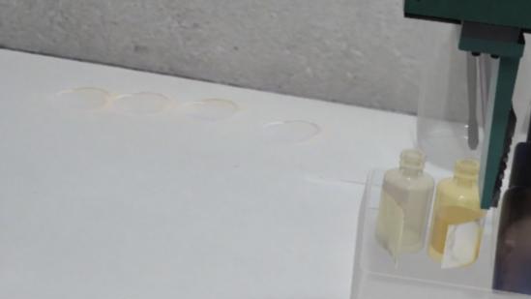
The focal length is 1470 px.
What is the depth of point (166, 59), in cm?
88.8
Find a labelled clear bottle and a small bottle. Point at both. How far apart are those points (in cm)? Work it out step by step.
Labelled clear bottle: pixel (394, 230), depth: about 69.6 cm
Small bottle: pixel (449, 228), depth: about 68.5 cm
Gap in the image plane: about 2.6 cm
Depth gap = 69.6 - 68.5 = 1.1 cm
Straight-line distance = sqrt(gap in the image plane^2 + depth gap^2) = sqrt(2.6^2 + 1.1^2) = 2.8 cm
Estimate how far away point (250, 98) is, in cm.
87.9
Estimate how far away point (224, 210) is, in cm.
73.2
